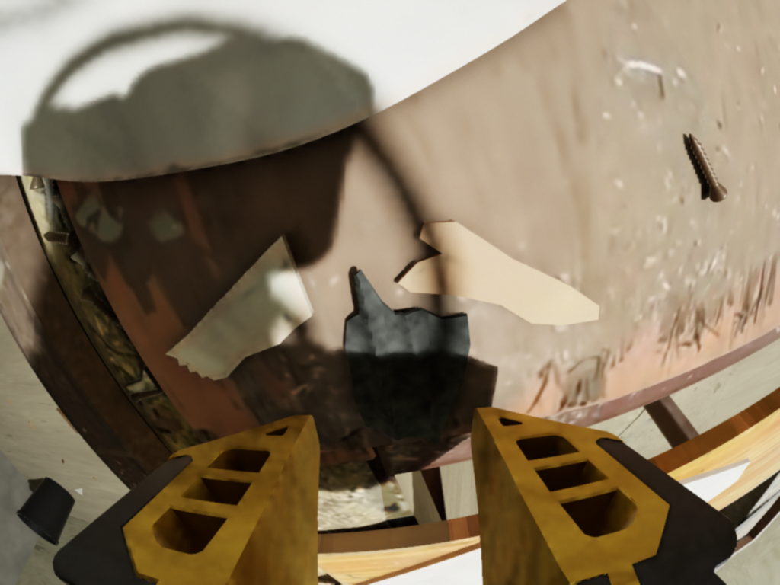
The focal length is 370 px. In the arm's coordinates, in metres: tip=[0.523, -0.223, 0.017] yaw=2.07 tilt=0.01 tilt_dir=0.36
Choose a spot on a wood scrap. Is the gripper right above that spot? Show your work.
Wood scrap: pixel (484, 270)
Going straight down, the gripper lands at: (394, 414)
Error right in the picture ≈ 0.022 m
Error up in the picture ≈ 0.040 m
Picture right, in the arm's axes = (cos(yaw), sin(yaw)) = (cos(2.07), sin(2.07)) = (-0.479, 0.878)
Picture up, in the arm's axes = (-sin(yaw), cos(yaw)) = (-0.878, -0.479)
Move = error right * picture right + error up * picture up = 0.022 * (-0.479, 0.878) + 0.040 * (-0.878, -0.479) = (-0.046, 0.000) m
New position = tip + move = (0.523, -0.223) + (-0.046, 0.000) = (0.477, -0.223) m
Length of the move = sqrt((-0.046)^2 + 0.000^2) = 0.046 m
Lined up (within 0.02 m)? 0.046 >= 0.02, so no
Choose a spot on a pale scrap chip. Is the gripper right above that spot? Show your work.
Pale scrap chip: pixel (252, 310)
Going straight down, the gripper lands at: (394, 414)
Error right in the picture ≈ -0.032 m
Error up in the picture ≈ 0.032 m
Picture right, in the arm's axes = (cos(yaw), sin(yaw)) = (cos(2.07), sin(2.07)) = (-0.479, 0.878)
Picture up, in the arm's axes = (-sin(yaw), cos(yaw)) = (-0.878, -0.479)
Move = error right * picture right + error up * picture up = -0.032 * (-0.479, 0.878) + 0.032 * (-0.878, -0.479) = (-0.013, -0.043) m
New position = tip + move = (0.523, -0.223) + (-0.013, -0.043) = (0.510, -0.266) m
Length of the move = sqrt((-0.013)^2 + (-0.043)^2) = 0.045 m
Lined up (within 0.02 m)? 0.045 >= 0.02, so no
